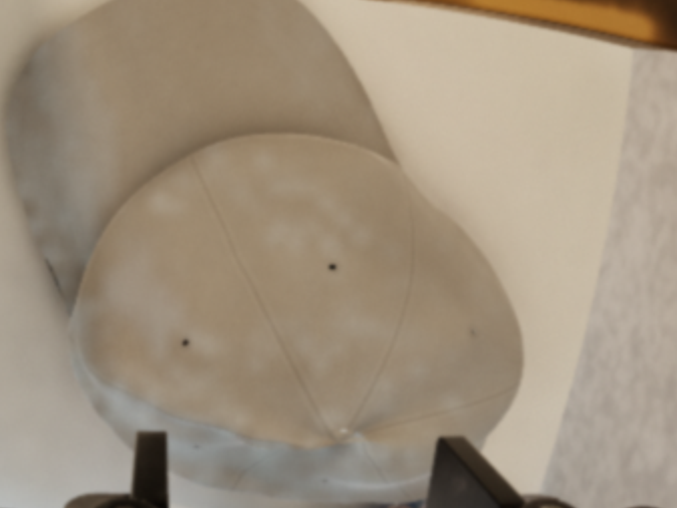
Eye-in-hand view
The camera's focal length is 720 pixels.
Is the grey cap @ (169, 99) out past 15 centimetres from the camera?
yes

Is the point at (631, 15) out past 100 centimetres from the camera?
no

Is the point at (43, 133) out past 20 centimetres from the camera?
yes

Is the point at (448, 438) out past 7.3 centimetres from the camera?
yes

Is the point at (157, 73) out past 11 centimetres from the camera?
yes

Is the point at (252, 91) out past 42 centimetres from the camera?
no

